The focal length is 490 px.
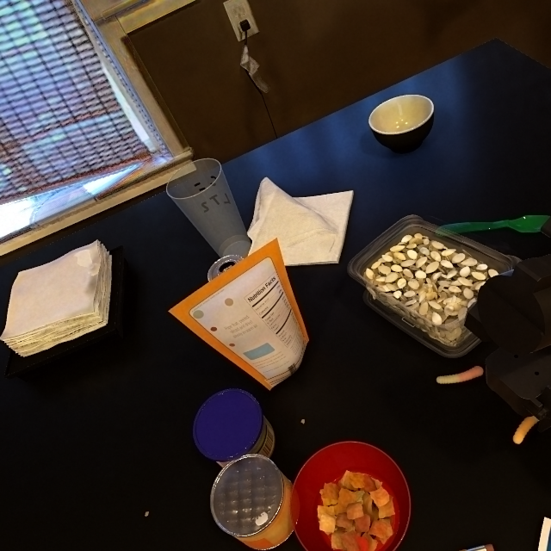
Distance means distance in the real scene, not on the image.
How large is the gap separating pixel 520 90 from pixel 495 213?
31.6 cm

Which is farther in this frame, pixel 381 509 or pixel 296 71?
pixel 296 71

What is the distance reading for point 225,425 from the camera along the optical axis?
57.1 centimetres

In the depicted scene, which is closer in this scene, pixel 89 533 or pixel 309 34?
pixel 89 533

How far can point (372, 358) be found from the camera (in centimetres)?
63.7

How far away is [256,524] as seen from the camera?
0.492 metres

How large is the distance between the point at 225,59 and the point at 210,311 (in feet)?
3.881

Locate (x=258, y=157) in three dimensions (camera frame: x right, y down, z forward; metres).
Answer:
(-0.036, -0.254, 1.044)

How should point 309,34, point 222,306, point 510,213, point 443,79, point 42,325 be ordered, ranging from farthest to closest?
point 309,34 > point 443,79 > point 42,325 > point 510,213 > point 222,306

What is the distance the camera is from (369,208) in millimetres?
822

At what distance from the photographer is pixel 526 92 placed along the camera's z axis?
87.7 cm

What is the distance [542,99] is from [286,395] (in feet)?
2.234

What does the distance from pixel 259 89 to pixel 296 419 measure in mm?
1215

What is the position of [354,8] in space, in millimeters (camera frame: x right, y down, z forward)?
(242, -821, 1496)

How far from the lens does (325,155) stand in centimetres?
96.5

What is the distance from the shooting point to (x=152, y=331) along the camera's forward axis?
0.810 meters

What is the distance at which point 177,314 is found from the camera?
0.555 m
